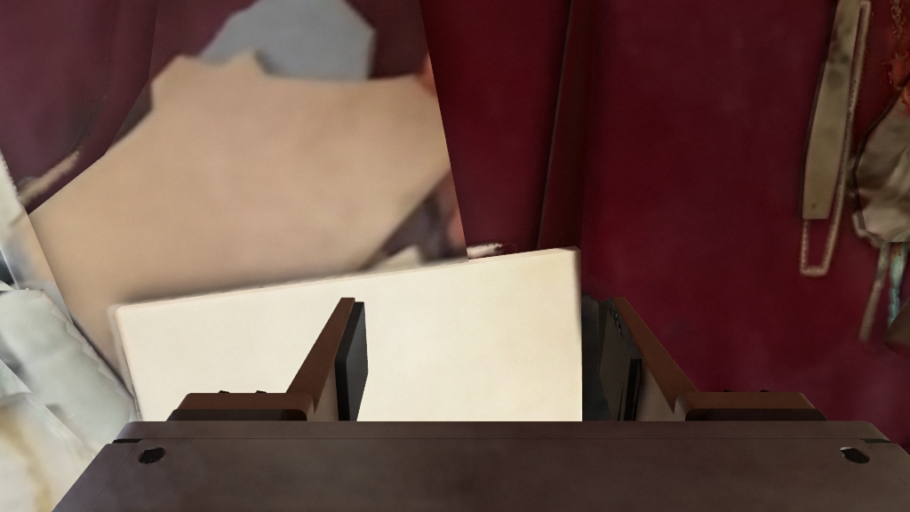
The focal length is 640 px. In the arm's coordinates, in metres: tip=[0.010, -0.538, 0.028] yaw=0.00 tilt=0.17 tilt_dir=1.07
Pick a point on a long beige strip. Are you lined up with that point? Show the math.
Long beige strip: at (832, 96)
Spot straight below the gripper: (470, 304)
Error right in the picture ≈ 0.158 m
Error up in the picture ≈ 0.074 m
Picture right, in the arm's axes = (cos(yaw), sin(yaw)) = (cos(0.00), sin(0.00)) = (1.000, 0.000)
Picture up, in the arm's axes = (-sin(yaw), cos(yaw)) = (0.000, 1.000)
Move = error right × picture right + error up × picture up = 0.158 × (1.000, 0.000) + 0.074 × (0.000, 1.000) = (0.158, 0.074) m
New position = tip + move = (0.010, -0.538) + (0.158, 0.074) = (0.168, -0.464) m
Length of the move = √(0.158² + 0.074²) = 0.174 m
Lined up (within 0.02 m)? 0.174 ≥ 0.02, so no
